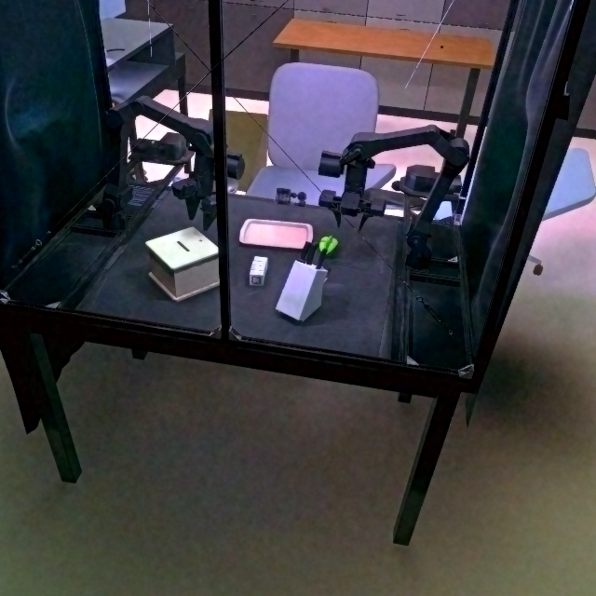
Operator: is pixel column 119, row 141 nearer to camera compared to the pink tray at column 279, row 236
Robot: Yes.
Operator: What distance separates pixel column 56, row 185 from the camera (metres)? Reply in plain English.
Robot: About 1.78 metres.
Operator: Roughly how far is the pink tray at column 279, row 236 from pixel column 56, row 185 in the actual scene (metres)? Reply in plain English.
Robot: Somewhere around 0.72 metres.
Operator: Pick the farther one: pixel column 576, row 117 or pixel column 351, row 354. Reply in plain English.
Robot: The farther one is pixel column 351, row 354.
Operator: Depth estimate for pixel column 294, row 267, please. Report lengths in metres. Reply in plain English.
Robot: Looks like 1.44 metres.
